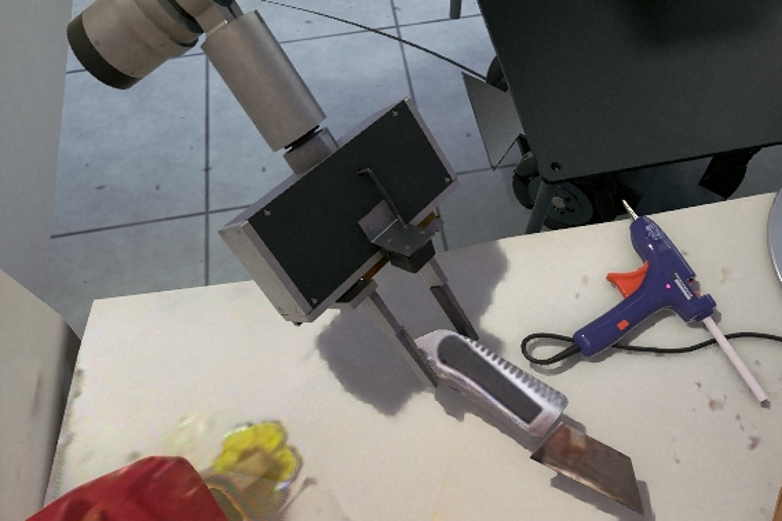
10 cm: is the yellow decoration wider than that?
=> no
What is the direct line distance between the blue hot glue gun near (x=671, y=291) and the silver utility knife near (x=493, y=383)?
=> about 18.6 cm
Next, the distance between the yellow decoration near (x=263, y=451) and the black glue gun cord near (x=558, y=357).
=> about 24.7 cm
